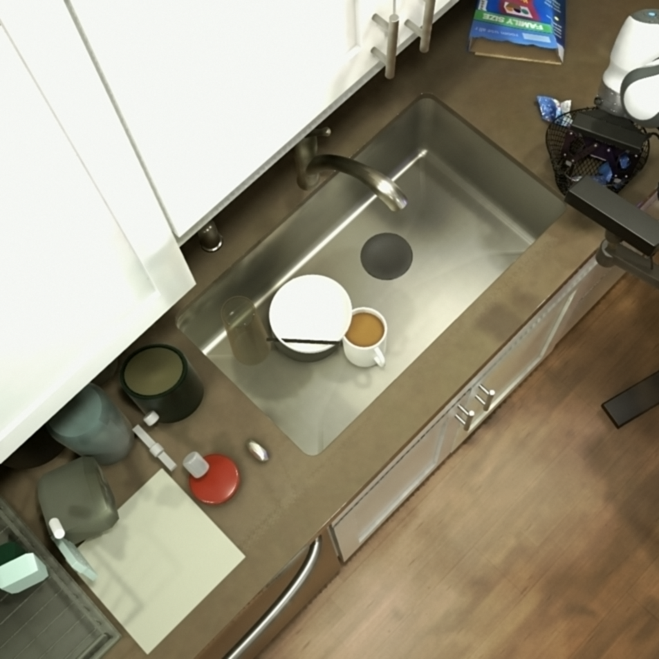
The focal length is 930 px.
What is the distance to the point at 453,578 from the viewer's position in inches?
96.00

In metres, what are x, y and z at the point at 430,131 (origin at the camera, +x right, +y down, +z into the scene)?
(0.222, -0.433, 2.027)

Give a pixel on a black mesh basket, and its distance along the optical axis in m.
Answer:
[561, 171], 1.690 m

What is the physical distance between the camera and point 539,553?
2450 mm

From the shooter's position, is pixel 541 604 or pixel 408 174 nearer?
pixel 408 174

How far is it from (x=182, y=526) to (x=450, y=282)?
2.553 ft

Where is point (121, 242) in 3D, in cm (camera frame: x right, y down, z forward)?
(-24.3, -10.2, 108.0)

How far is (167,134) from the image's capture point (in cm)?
97.4

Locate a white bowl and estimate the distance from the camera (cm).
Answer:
(326, 306), 184.7 cm

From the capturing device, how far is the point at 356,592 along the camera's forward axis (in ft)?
8.000

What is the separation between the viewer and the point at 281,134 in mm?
1161

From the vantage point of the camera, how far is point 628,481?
2.503 metres

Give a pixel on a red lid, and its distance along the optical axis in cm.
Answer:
[218, 478], 161.3 cm

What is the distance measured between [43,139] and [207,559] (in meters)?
0.927

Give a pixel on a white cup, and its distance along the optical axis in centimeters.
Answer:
(369,352), 183.4 centimeters

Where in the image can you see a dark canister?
[161, 369]

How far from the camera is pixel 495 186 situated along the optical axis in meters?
1.986

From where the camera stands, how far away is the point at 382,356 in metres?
1.821

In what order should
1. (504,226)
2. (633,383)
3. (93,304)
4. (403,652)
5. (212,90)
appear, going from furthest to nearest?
(633,383) → (403,652) → (504,226) → (93,304) → (212,90)

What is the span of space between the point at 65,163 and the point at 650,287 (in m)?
2.152

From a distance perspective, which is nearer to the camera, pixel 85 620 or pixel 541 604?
pixel 85 620

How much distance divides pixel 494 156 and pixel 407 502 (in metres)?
1.038

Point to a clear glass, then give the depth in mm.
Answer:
(242,327), 1747 mm
